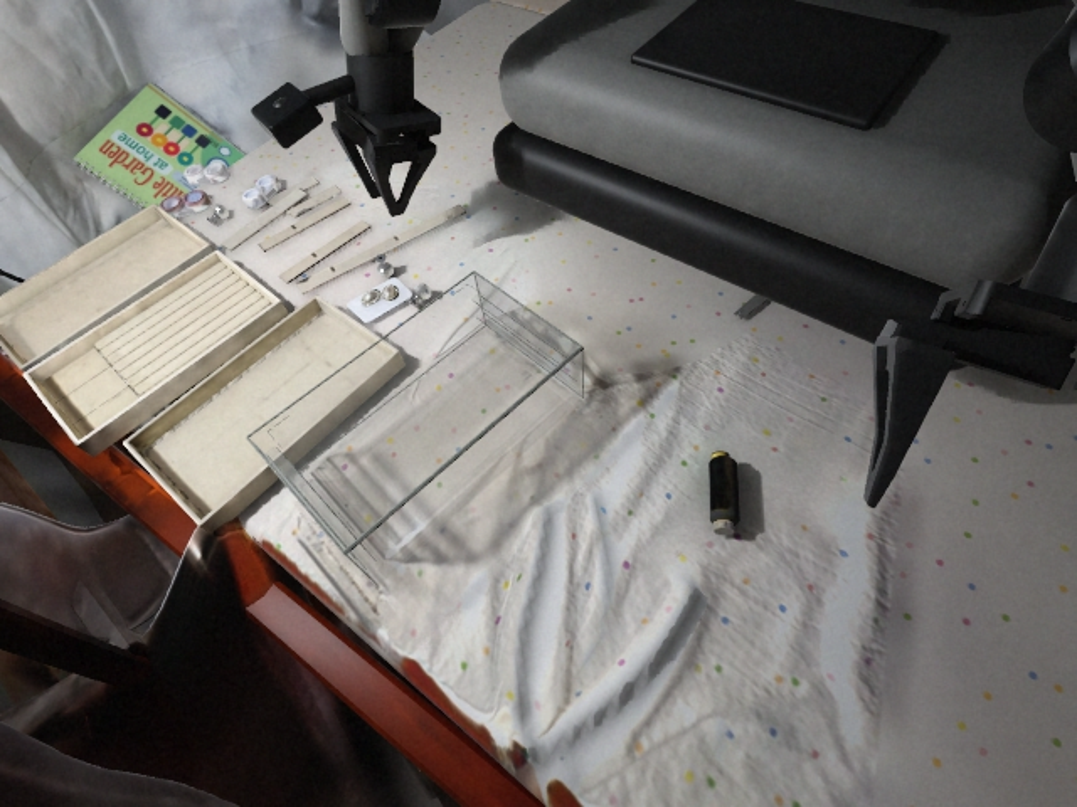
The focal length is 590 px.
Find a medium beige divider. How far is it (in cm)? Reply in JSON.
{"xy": [334, 209], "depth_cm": 72.2}
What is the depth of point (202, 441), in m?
0.545
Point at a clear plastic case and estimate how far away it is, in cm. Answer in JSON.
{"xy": [441, 365], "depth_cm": 48.1}
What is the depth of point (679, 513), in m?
0.476
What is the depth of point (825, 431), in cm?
50.7
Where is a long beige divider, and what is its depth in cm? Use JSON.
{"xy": [357, 259], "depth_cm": 66.8}
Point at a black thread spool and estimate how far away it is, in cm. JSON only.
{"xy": [721, 478], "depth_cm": 46.6}
